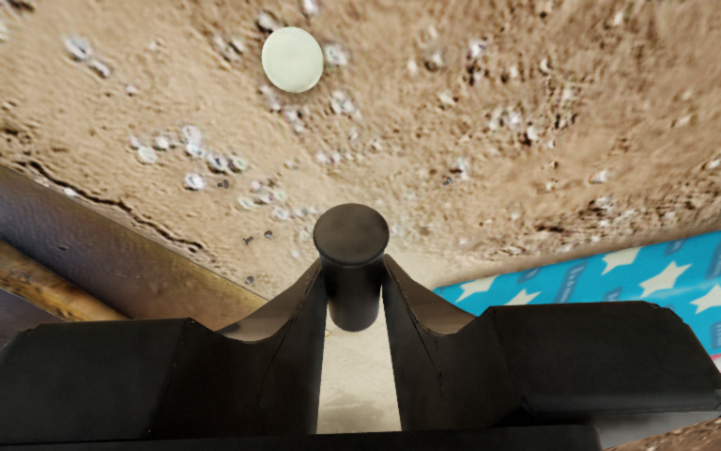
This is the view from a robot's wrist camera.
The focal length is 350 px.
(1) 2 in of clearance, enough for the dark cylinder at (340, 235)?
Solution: Yes.
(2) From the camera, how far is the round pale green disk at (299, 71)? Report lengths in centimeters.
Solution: Roughly 20.7 cm.
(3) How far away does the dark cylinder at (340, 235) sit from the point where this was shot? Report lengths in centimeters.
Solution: Estimated at 11.7 cm.
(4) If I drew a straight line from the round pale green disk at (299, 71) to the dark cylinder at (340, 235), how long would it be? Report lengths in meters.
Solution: approx 0.133 m
